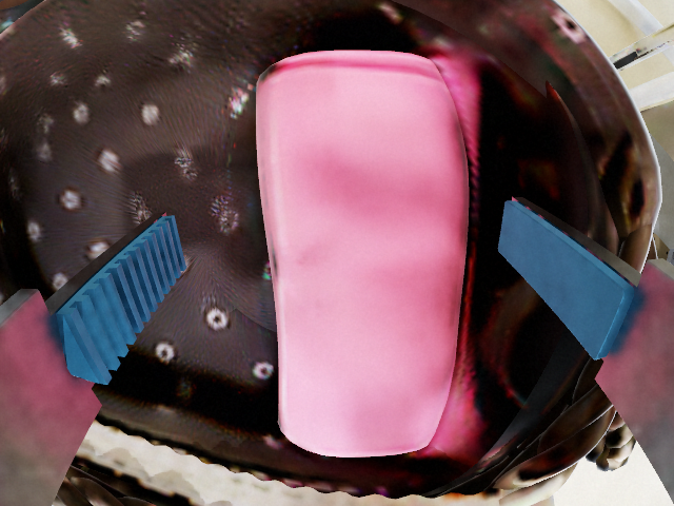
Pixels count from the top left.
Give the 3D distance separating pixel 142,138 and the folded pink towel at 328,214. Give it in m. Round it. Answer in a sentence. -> The estimated distance from the folded pink towel at 328,214 to pixel 142,138 is 0.12m.
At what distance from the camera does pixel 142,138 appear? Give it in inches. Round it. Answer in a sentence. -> Looking through the camera, pixel 142,138 is about 6in away.
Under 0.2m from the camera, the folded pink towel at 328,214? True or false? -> true
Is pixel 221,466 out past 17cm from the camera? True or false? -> false
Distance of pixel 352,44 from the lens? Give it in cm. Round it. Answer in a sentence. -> In this image, the depth of pixel 352,44 is roughly 10cm.
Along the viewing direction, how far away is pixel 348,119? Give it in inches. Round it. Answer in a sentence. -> The range from the camera to pixel 348,119 is 4in.
